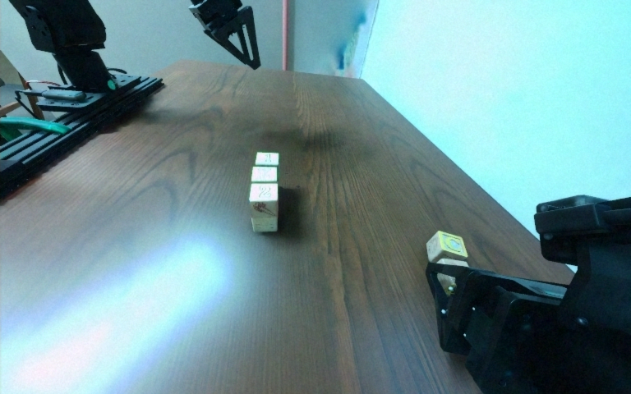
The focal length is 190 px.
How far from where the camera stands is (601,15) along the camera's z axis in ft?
0.926

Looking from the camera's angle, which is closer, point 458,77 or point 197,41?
point 458,77

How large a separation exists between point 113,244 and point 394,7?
1.171 meters

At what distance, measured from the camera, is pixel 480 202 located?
0.352 m

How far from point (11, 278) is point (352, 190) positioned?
15.33 inches

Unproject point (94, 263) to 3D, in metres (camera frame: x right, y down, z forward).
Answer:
(-0.228, 0.068, 0.199)

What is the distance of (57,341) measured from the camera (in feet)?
0.505

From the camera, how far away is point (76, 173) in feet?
0.928

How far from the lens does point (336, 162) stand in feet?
1.276

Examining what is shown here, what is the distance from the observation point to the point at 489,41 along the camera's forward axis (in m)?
0.436

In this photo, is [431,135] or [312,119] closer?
[312,119]

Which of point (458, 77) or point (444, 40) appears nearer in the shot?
point (458, 77)

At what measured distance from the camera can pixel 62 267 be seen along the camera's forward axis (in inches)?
7.57

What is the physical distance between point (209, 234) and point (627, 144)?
56.6 cm

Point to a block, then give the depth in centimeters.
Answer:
(269, 178), 23.4 centimeters

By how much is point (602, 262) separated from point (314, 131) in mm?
448

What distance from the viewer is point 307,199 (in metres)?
0.303

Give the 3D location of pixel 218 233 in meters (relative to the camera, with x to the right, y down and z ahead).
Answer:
(-0.121, 0.046, 0.241)
